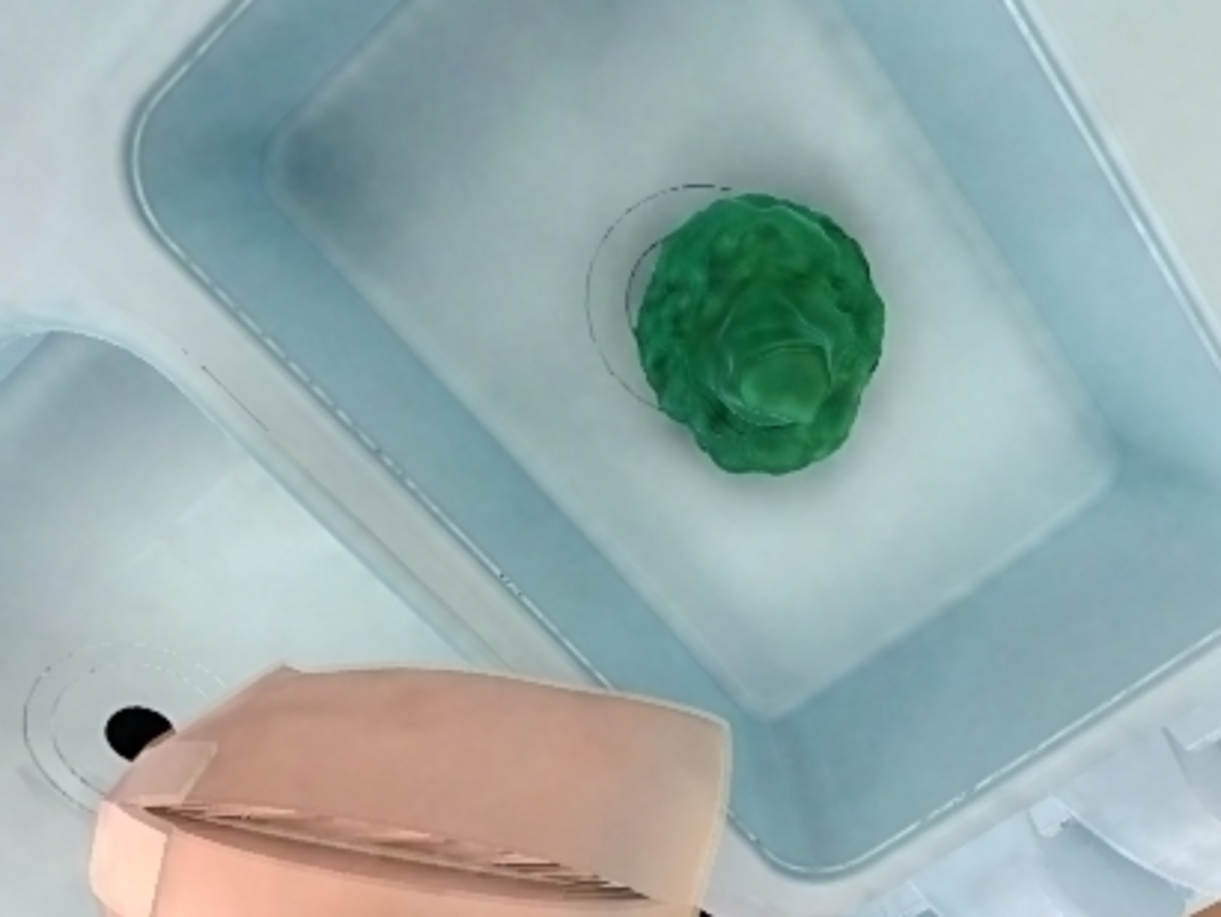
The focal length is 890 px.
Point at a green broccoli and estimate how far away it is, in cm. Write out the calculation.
Position in the image: (784, 275)
Endpoints: (710, 457), (807, 208)
Apparent size = √((807 − 710)² + (457 − 208)²) = 267 px
Real size ≈ 5.0 cm
Depth = focal length × real size ÷ apparent size = 890 × 5.0 ÷ 267 = 16.7 cm
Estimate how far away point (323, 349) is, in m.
0.155
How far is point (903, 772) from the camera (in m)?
0.189
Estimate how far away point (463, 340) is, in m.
0.192
